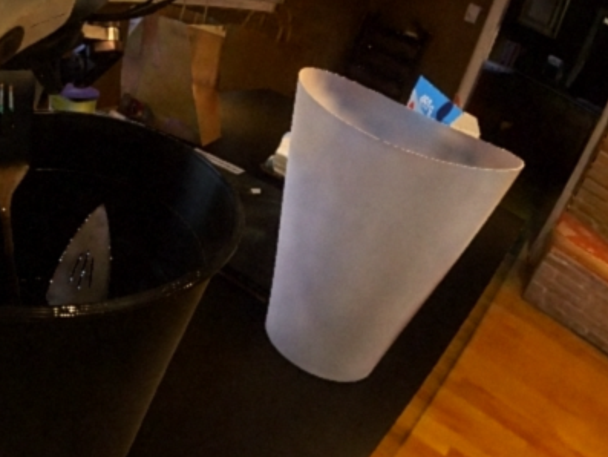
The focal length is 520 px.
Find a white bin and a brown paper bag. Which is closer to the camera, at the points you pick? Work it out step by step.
White bin: at (339, 302), depth ≈ 55.6 cm
Brown paper bag: at (178, 106), depth ≈ 106.7 cm
Compare the depths: 55.6 < 106.7
Answer: white bin
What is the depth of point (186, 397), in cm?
55.2
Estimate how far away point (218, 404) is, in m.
0.558
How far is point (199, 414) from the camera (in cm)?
53.9
